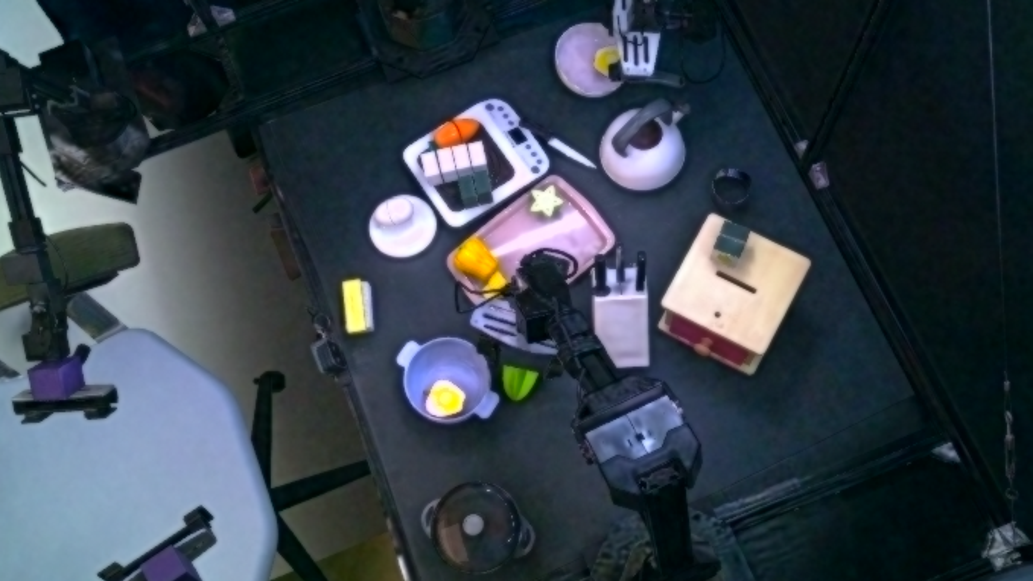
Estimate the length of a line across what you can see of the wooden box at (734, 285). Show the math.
Real size ≈ 17.7 cm
Edges: (699, 354), (760, 236)
Apparent size = √((760 − 699)² + (354 − 236)²) = 133 px
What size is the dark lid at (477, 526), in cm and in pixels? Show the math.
Real size ≈ 12.0 cm
Edges: (443, 561), (509, 495)
Apparent size = √((509 − 443)² + (561 − 495)²) = 93 px
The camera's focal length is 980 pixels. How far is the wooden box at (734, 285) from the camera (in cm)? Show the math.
Depth = focal length × real size ÷ apparent size = 980 × 17.7 ÷ 133 = 130.4 cm
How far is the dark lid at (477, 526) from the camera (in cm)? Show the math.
Depth = focal length × real size ÷ apparent size = 980 × 12.0 ÷ 93 = 126.5 cm
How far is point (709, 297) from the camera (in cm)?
129.6
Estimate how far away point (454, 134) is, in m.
1.428
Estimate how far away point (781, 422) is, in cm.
136.1
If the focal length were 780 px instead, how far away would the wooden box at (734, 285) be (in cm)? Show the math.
Depth = focal length × real size ÷ apparent size = 780 × 17.7 ÷ 133 = 103.8 cm
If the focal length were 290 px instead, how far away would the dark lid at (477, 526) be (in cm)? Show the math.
Depth = focal length × real size ÷ apparent size = 290 × 12.0 ÷ 93 = 37.4 cm
